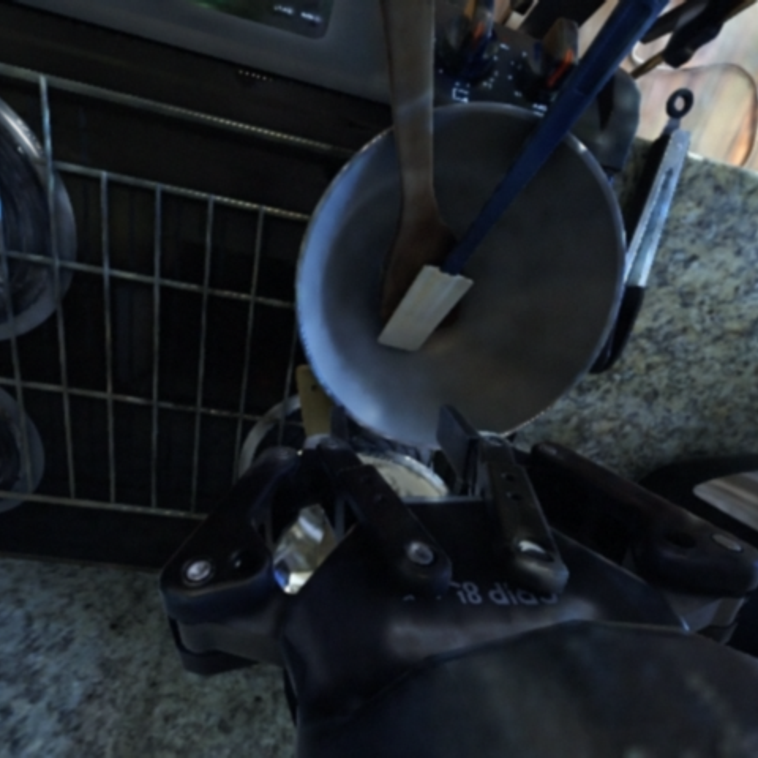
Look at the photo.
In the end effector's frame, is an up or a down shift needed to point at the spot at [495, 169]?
Up.
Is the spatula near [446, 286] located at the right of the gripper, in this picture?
Yes.
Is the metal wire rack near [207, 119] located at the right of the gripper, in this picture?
No.
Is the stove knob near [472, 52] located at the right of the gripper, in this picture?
Yes.
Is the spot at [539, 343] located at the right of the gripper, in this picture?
Yes.
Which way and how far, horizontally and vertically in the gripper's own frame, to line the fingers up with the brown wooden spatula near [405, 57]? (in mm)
Right: 1 mm; up: 159 mm.
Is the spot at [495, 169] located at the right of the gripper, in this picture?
Yes.
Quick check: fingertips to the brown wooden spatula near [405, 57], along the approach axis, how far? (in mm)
15 mm.
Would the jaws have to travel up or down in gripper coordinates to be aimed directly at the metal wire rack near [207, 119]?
Up.
